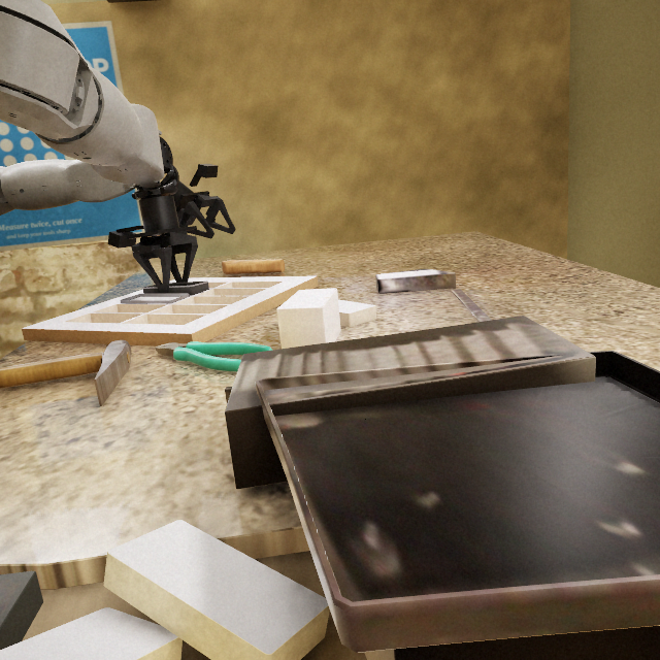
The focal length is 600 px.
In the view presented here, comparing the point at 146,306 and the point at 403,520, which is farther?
the point at 146,306

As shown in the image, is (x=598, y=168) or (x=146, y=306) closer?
(x=146, y=306)

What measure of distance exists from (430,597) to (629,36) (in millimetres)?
2229

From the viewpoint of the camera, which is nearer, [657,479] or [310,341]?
[657,479]

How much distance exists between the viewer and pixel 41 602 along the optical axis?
1.069ft

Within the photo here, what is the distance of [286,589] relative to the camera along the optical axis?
286 mm

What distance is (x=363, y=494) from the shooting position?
0.271 meters

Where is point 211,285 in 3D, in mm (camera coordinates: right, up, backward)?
(-215, 82, -1090)

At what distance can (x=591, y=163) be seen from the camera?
2011 mm

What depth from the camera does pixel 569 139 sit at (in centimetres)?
198.0

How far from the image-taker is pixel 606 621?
7.20 inches

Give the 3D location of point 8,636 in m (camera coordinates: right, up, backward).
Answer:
(-0.155, -0.148, -0.289)

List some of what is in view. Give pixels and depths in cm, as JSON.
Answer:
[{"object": "white-topped rectangular block", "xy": [195, 606], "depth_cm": 26.3}, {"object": "hammer", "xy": [107, 369], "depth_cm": 59.6}]

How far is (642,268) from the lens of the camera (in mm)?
2134

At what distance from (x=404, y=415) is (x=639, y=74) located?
2.076 m

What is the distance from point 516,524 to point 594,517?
1.24 inches

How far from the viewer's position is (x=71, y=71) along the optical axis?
56.0cm

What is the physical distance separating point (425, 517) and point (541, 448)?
3.33 inches
